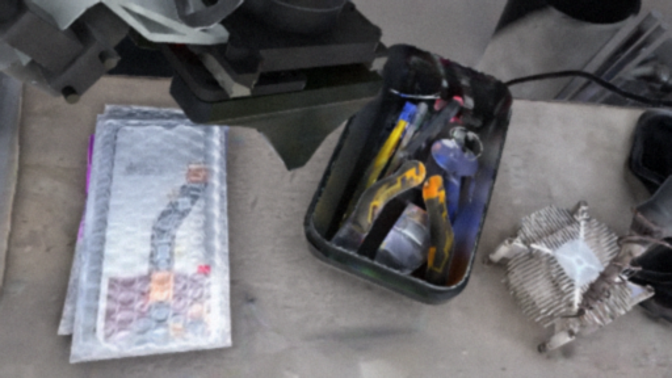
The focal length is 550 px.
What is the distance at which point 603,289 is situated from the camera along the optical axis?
33.8 centimetres

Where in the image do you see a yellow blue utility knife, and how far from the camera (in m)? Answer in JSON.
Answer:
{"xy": [373, 167], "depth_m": 0.426}

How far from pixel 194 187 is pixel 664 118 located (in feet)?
1.276

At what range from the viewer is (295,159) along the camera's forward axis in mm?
311

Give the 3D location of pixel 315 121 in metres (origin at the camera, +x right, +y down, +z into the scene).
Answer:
(-0.010, -0.033, 0.270)

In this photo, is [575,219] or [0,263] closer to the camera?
[0,263]

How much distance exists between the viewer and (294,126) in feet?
0.863

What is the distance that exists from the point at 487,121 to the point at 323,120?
8.96 inches

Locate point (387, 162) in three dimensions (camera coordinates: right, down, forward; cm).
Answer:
(4.2, -2.2, 44.8)

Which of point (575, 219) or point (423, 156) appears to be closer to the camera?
point (575, 219)

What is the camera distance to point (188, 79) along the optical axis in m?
0.205

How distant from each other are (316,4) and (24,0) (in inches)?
3.96

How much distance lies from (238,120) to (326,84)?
45 millimetres

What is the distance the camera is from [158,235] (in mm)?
359

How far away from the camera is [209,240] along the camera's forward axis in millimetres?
363

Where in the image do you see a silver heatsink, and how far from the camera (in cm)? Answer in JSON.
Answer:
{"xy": [554, 240], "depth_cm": 38.5}

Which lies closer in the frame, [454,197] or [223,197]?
[223,197]

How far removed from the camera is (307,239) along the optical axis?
354 millimetres

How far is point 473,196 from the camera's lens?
0.408m

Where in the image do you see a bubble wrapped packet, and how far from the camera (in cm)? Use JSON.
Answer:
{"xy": [143, 218], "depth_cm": 36.3}
